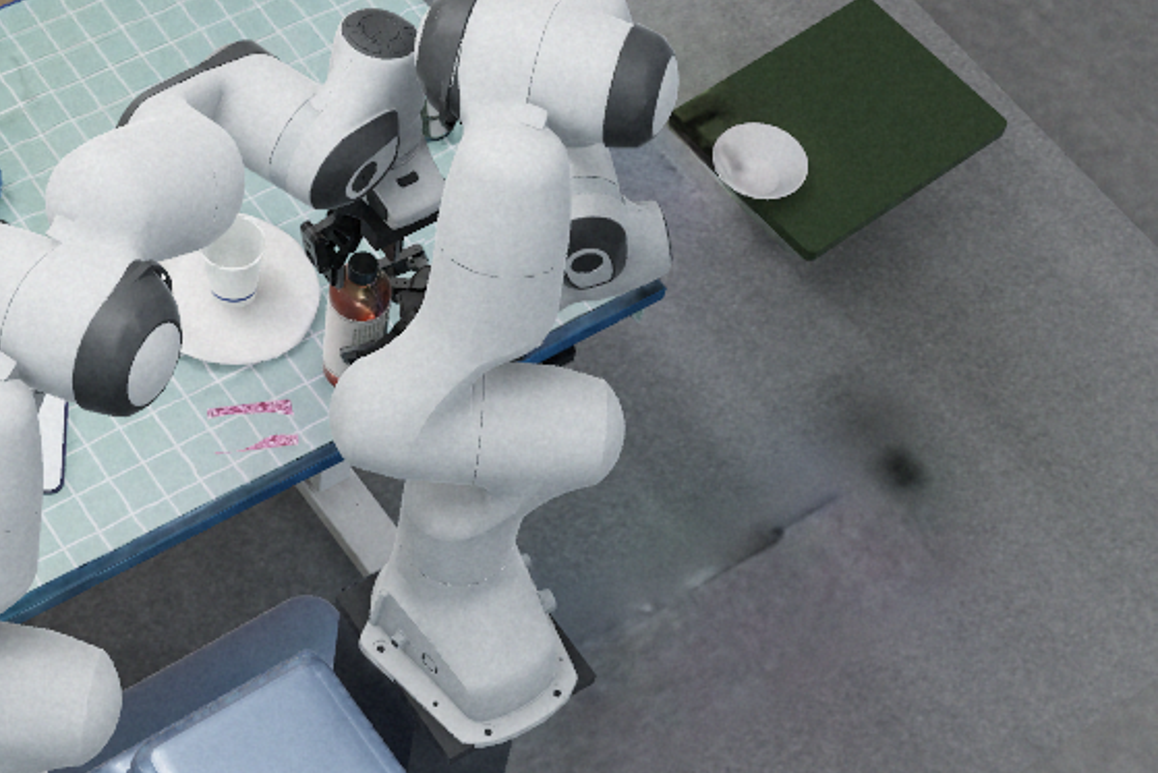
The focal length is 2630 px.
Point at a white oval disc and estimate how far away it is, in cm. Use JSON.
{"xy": [773, 156], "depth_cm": 364.7}
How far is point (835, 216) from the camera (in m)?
3.616
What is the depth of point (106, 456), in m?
2.634
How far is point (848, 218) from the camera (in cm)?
361.6
